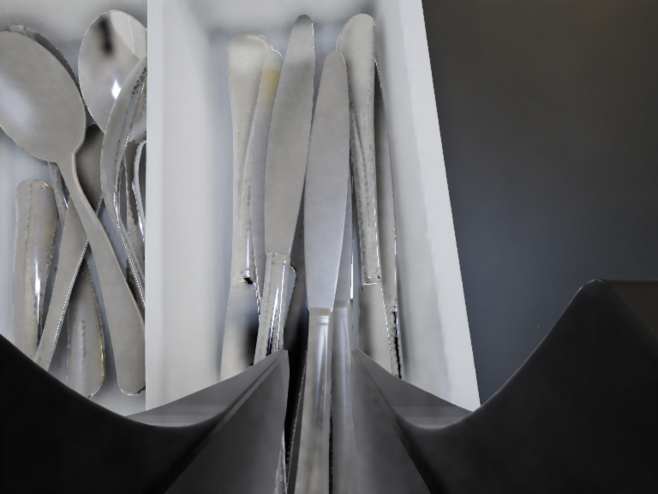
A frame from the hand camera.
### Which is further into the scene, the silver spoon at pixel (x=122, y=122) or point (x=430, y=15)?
point (x=430, y=15)

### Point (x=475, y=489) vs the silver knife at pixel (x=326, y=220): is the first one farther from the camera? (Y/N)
N

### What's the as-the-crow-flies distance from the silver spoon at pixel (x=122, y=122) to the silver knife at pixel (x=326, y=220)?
81 mm

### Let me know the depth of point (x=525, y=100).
187 mm

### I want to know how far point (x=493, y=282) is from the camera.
173 mm

